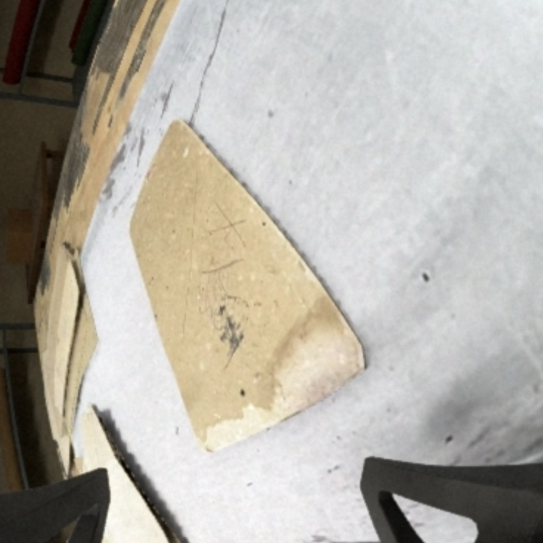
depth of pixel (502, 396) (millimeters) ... 109
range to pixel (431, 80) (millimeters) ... 119
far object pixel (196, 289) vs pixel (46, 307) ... pixel (46, 307)
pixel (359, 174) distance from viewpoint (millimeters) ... 155
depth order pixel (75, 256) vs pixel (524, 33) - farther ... pixel (75, 256)
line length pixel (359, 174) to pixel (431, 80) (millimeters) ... 54
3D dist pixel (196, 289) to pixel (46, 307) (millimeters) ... 814
